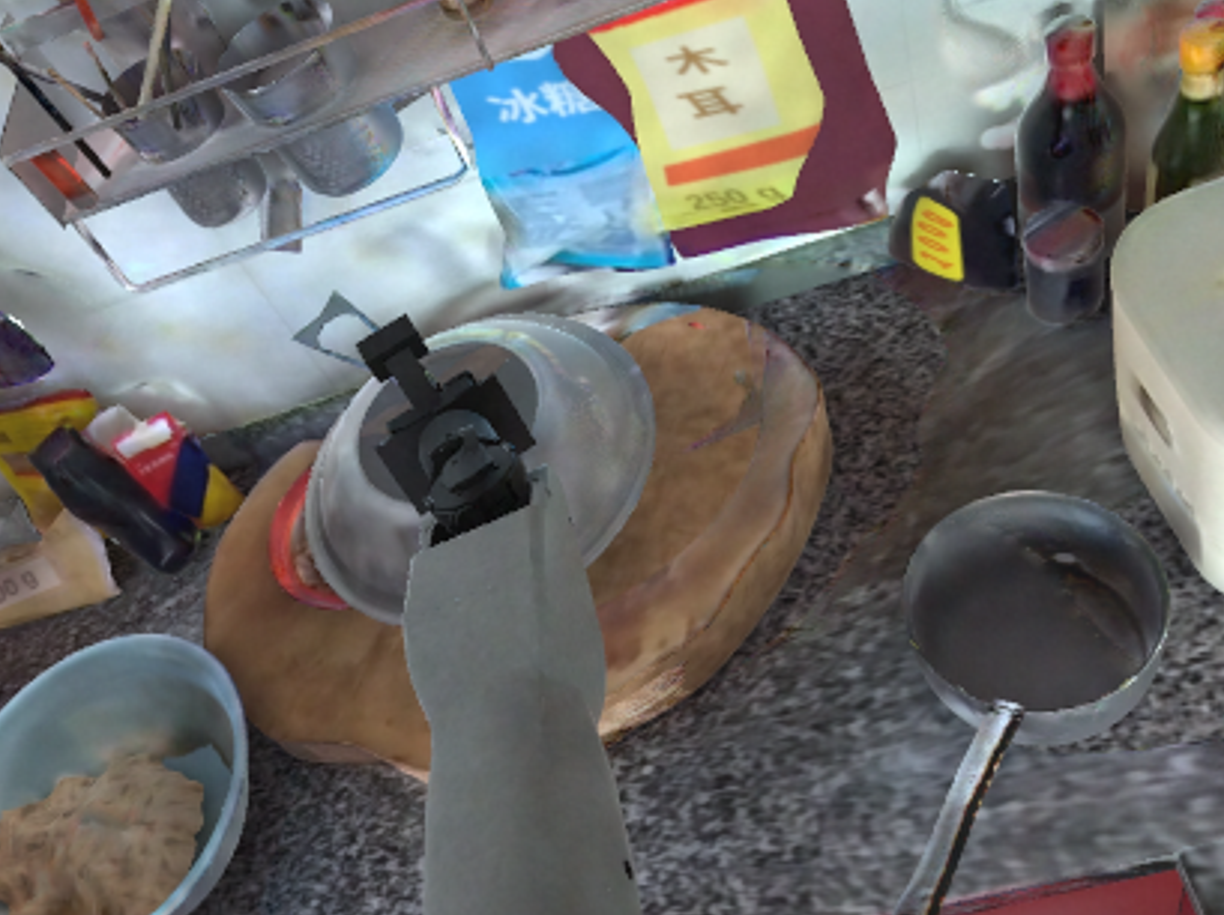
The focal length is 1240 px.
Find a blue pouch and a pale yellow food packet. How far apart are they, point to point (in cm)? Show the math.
Blue pouch: at (540, 133), depth ≈ 96.3 cm
Pale yellow food packet: at (61, 578), depth ≈ 125.5 cm
Difference in the image plane ≈ 61.9 cm
Depth difference = 125.5 − 96.3 = 29.2 cm
Distance = √(difference in the image plane² + depth difference²) = √(61.9² + 29.2²) = 68.4 cm
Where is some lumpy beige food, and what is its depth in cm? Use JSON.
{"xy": [103, 826], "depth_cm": 103.7}
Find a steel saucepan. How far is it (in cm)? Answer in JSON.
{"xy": [1063, 632], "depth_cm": 91.9}
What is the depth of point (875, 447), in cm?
106.6
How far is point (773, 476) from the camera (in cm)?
98.9
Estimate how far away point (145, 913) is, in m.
0.981
